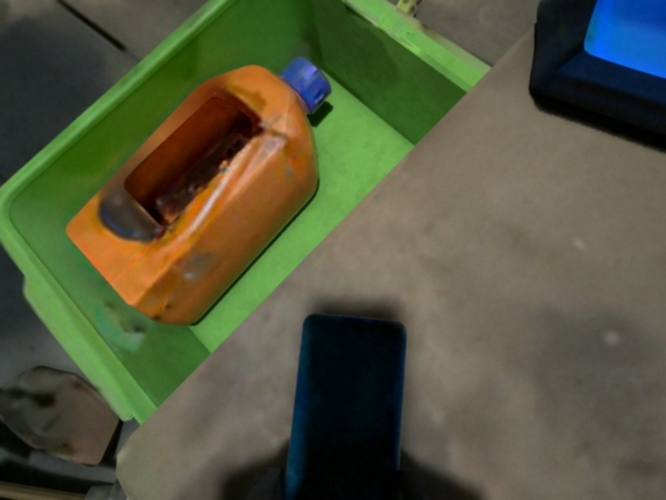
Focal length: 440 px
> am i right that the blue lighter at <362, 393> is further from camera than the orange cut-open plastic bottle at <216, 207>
Nope
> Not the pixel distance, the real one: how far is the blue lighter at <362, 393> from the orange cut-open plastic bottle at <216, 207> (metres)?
Approx. 0.219 meters
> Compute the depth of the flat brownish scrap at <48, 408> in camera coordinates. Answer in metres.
Approx. 0.340 meters
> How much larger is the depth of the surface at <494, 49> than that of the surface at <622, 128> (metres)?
Approx. 0.239 meters
